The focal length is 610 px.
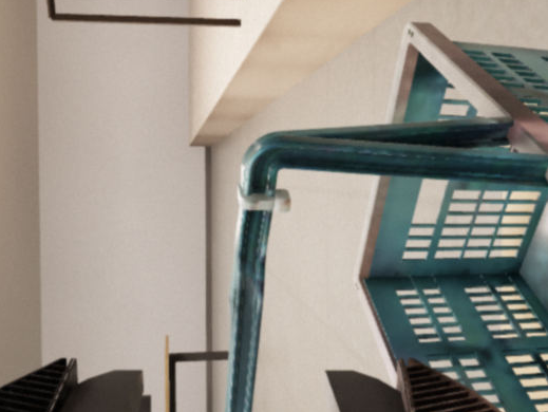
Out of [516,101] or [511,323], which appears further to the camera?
[511,323]

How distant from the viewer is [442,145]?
24.7cm

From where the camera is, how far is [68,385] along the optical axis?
0.540 ft

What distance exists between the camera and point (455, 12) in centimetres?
147.9

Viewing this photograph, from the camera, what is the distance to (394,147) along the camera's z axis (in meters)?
0.22

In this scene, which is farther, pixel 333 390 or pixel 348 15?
pixel 348 15

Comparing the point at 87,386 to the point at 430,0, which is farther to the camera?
the point at 430,0

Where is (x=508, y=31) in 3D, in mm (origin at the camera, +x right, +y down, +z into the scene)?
(477, -356, 1255)

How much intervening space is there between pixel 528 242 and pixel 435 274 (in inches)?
2.77

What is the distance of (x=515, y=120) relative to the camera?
0.25 meters

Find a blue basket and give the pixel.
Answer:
[470, 164]

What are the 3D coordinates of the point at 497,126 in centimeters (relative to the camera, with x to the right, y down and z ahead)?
(9.0, -3.2, 24.9)

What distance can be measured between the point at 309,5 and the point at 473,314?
1498 mm

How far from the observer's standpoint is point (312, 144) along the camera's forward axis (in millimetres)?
217

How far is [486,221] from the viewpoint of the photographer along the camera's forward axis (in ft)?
4.44

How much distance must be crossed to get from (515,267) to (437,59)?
0.711ft

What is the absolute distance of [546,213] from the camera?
43.7 cm

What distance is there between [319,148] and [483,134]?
0.08m
